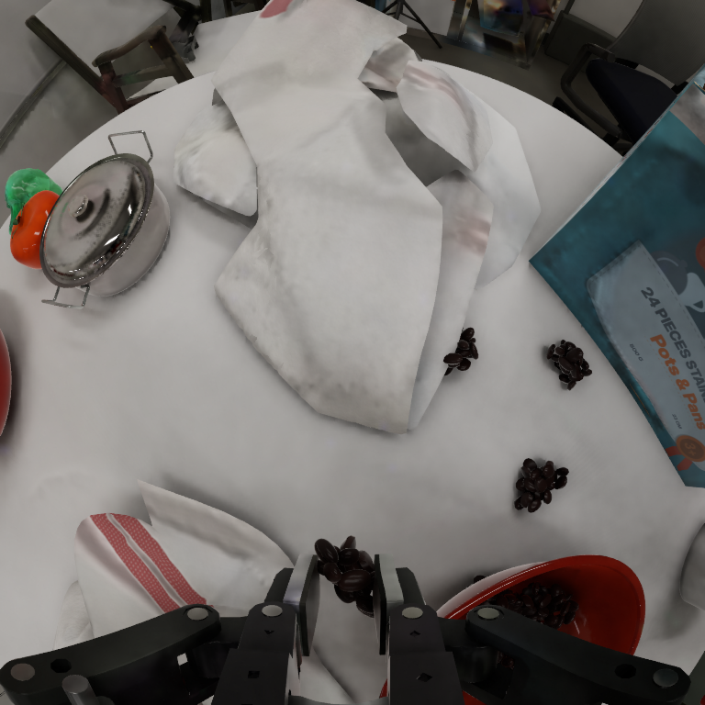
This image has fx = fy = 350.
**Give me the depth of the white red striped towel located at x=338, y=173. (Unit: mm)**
156 mm

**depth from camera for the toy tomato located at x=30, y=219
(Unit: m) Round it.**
0.17 m

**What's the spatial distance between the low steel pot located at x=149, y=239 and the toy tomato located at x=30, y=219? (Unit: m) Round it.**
0.12 m

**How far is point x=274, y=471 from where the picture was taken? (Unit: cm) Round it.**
18 cm

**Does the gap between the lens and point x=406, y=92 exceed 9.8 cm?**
Yes

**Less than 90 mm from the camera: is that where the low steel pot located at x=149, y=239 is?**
No

